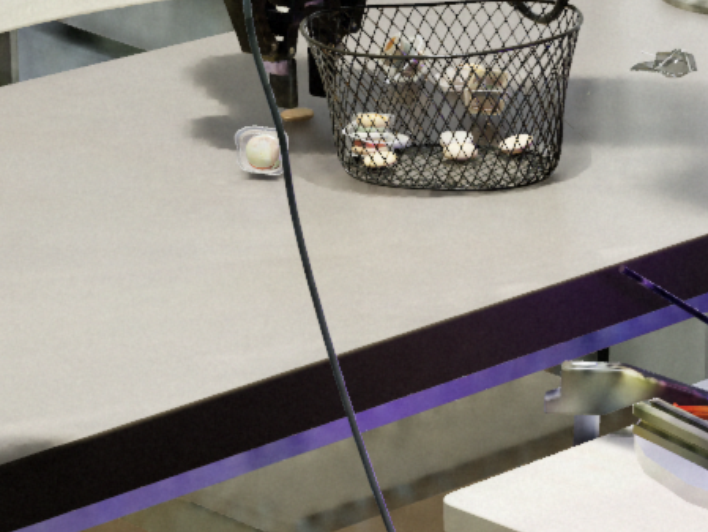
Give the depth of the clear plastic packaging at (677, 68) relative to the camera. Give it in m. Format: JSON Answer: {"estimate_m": 2.79}
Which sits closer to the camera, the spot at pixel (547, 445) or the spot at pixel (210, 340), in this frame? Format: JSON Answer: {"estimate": "spot at pixel (210, 340)"}
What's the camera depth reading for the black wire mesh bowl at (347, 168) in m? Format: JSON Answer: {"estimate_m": 2.55}
